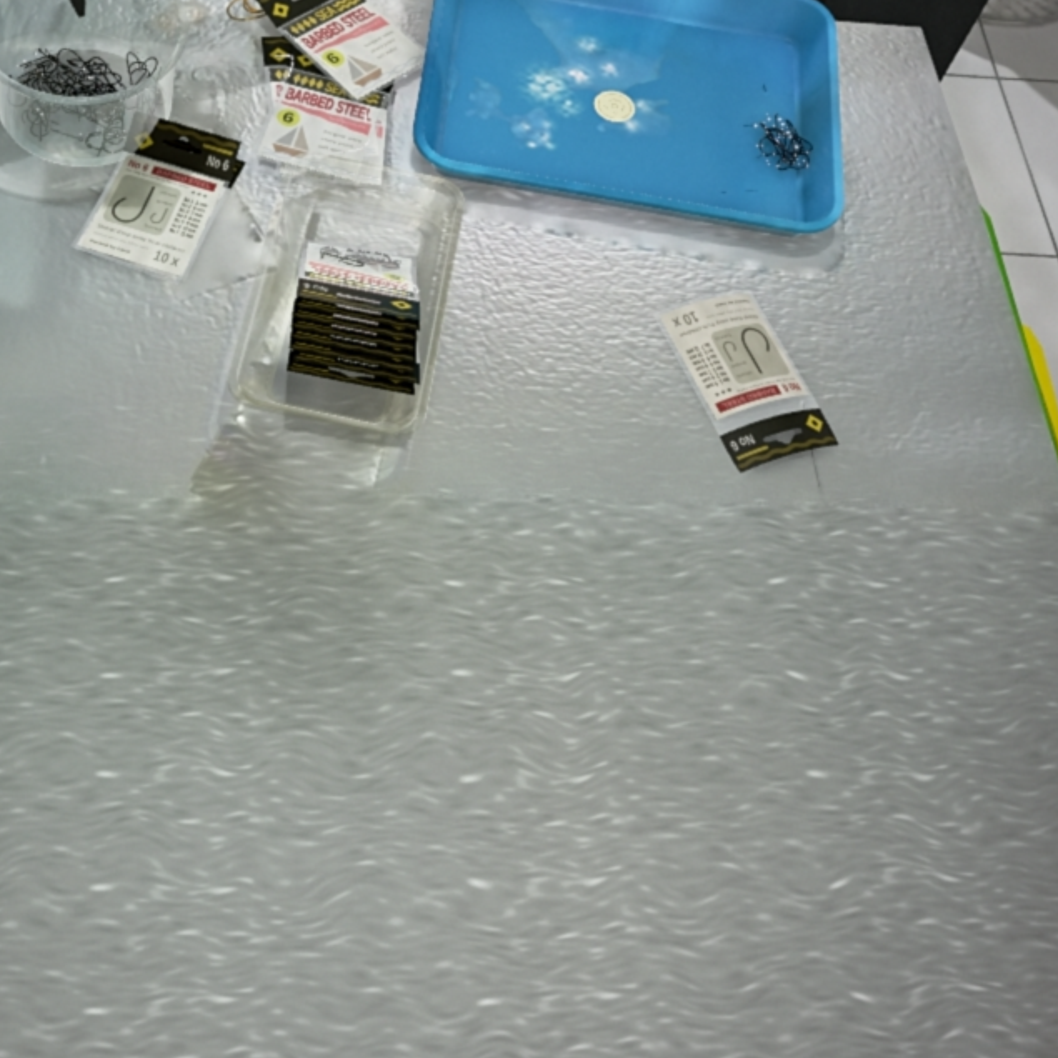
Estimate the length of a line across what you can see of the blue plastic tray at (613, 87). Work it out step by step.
Physical span ≈ 27.6 cm
Edges: (424, 50), (841, 123)
Apparent span = √((841 - 424)² + (123 - 50)²) = 423 px
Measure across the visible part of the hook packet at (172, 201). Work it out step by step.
Physical span ≈ 7.0 cm
Edges: (111, 174), (212, 219)
Apparent span = √((212 - 111)² + (219 - 174)²) = 111 px
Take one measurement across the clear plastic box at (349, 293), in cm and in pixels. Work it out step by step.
Physical span ≈ 11.2 cm
Edges: (255, 274), (444, 313)
Apparent span = √((444 - 255)² + (313 - 274)²) = 193 px
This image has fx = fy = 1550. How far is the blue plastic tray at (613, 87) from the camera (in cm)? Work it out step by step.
Distance from the camera = focal length × physical span / apparent span = 1550 × 27.6 / 423 = 101.1 cm
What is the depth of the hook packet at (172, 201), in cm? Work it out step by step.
Distance from the camera = focal length × physical span / apparent span = 1550 × 7.0 / 111 = 97.7 cm
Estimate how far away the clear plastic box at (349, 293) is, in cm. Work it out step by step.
Distance from the camera = focal length × physical span / apparent span = 1550 × 11.2 / 193 = 89.9 cm
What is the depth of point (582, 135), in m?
1.02
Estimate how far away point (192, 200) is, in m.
0.95
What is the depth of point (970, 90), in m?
2.17
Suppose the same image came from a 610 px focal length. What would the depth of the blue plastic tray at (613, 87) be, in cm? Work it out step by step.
Distance from the camera = focal length × physical span / apparent span = 610 × 27.6 / 423 = 39.8 cm
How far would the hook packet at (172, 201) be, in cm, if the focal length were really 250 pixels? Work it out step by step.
Distance from the camera = focal length × physical span / apparent span = 250 × 7.0 / 111 = 15.8 cm
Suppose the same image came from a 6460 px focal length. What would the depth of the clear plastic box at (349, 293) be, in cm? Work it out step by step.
Distance from the camera = focal length × physical span / apparent span = 6460 × 11.2 / 193 = 374.9 cm
